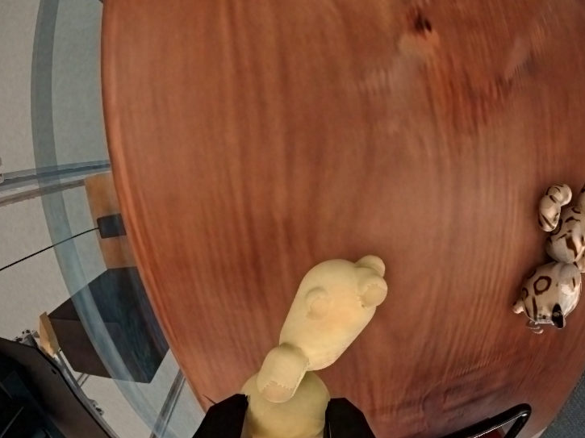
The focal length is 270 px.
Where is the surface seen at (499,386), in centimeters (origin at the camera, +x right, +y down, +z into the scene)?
(15.5, 12.6, 13.5)

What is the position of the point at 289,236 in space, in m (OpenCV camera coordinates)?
(-0.001, 0.007, 0.104)

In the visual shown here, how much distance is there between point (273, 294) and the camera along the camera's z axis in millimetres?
110

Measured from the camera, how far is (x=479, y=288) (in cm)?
11.2

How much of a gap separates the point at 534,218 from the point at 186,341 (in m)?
0.189

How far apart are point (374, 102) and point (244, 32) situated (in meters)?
0.056

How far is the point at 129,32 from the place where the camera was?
0.082 meters

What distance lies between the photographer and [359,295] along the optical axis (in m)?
0.062

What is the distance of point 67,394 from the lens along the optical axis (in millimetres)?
119

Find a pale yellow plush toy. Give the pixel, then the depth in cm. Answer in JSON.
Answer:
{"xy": [287, 381], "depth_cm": 5.9}

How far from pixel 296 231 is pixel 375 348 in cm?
7.2

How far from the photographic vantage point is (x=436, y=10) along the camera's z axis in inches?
3.20

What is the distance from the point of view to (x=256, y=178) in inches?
3.89

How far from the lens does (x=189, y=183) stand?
99 mm

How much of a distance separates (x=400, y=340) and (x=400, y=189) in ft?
0.244

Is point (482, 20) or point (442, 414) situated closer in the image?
point (482, 20)

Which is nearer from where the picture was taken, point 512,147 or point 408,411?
point 512,147

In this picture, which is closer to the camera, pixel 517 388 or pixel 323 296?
pixel 323 296

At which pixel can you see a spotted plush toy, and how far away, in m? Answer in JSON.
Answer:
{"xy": [567, 244], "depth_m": 0.088}
